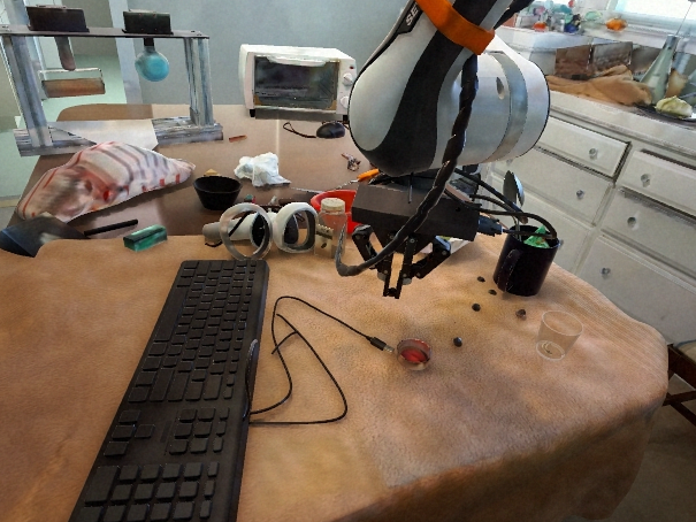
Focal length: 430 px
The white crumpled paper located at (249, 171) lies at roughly 102.9 cm from the camera.
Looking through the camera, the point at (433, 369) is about 56.3 cm away.
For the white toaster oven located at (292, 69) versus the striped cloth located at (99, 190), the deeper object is the white toaster oven.
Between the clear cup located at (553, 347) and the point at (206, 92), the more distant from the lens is the point at (206, 92).
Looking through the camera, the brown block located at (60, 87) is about 98.8 cm away.
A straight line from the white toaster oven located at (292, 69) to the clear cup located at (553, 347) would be 119.5 cm long.
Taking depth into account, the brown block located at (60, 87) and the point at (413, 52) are 100.6 cm apart.
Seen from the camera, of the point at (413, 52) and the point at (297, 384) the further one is the point at (297, 384).
